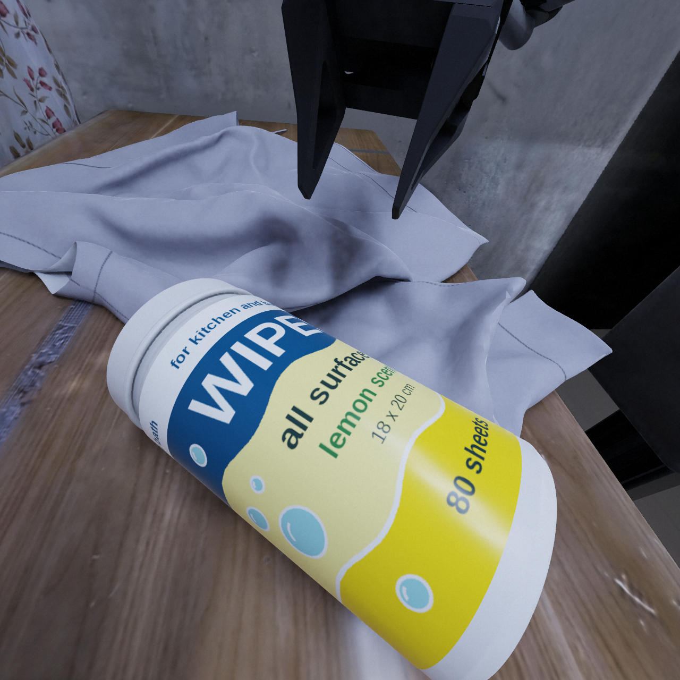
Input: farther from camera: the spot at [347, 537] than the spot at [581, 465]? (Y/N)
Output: N.
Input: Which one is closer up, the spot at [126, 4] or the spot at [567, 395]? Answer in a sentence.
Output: Of the spot at [126, 4] and the spot at [567, 395], nearest the camera position is the spot at [126, 4].
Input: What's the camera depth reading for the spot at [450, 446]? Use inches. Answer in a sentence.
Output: The range from the camera to the spot at [450, 446] is 4.7 inches.
